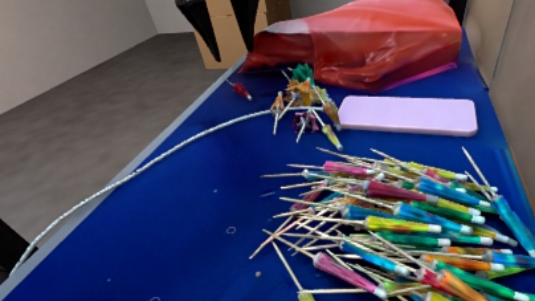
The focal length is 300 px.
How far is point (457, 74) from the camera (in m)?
0.434
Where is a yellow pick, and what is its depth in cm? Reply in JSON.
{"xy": [306, 297], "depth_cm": 19.8}
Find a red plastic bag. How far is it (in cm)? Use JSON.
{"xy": [368, 47], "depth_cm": 44.5}
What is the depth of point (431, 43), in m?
0.419
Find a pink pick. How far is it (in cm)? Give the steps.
Position in the image: (322, 261)
Edge pixels: (273, 236), (389, 294)
Apparent size = √((389 − 273)² + (294 − 236)²) = 130 px
Physical size ≈ 9.2 cm
Depth = focal length × physical size ÷ apparent size = 300 × 9.2 ÷ 130 = 21.2 cm
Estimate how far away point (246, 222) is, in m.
0.267
